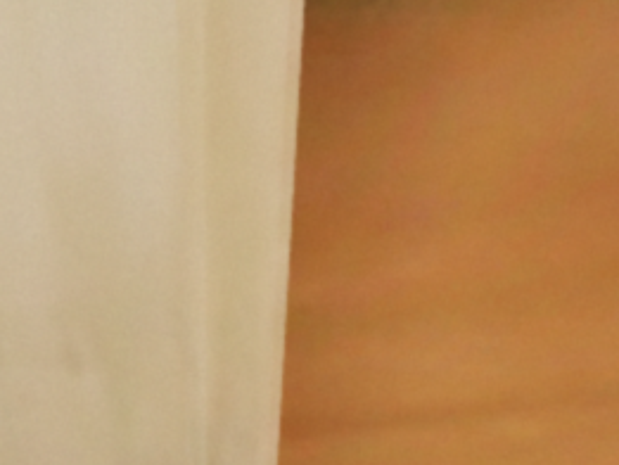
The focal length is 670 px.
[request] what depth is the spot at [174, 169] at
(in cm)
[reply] Its depth is about 6.9 centimetres.
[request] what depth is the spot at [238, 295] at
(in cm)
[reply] Its depth is about 7.2 centimetres.
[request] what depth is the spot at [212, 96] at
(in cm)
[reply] Its depth is about 6.2 centimetres.
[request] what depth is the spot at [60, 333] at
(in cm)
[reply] Its depth is about 7.8 centimetres.
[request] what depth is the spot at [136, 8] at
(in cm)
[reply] Its depth is about 6.2 centimetres.
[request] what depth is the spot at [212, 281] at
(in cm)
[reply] Its depth is about 7.1 centimetres.
